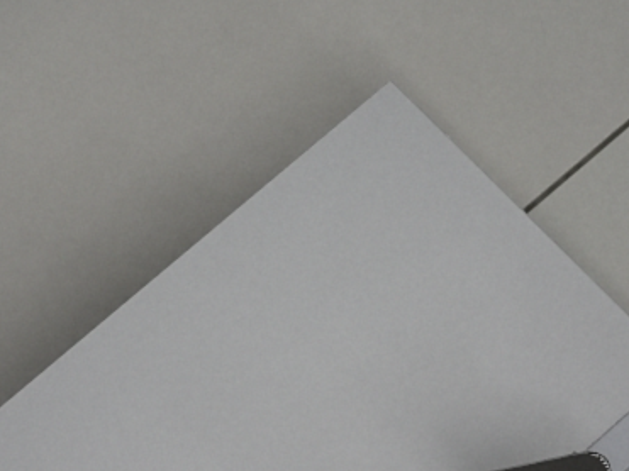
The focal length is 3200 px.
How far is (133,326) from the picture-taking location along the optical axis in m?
2.089

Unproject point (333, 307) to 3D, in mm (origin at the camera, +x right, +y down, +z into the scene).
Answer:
(12, 47, 2088)

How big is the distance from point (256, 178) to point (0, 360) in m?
0.236

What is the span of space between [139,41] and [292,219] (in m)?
0.389

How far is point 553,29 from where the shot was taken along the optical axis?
2.442 meters

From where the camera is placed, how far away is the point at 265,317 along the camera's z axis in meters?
2.087

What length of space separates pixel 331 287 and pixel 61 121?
0.414 m

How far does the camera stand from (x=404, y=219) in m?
2.109

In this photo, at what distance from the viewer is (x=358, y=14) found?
245.6 centimetres

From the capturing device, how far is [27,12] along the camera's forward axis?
247.1 centimetres

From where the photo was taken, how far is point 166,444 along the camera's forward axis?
205.7cm

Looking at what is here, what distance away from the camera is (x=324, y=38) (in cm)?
245.0

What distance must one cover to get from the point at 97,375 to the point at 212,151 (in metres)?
0.379

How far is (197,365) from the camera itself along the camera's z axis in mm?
2077

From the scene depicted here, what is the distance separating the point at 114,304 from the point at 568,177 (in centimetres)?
35.4

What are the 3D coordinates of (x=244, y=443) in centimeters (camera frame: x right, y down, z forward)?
(-4.5, 13.4, 205.5)

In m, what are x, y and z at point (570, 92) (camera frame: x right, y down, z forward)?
(0.194, -0.108, 2.421)
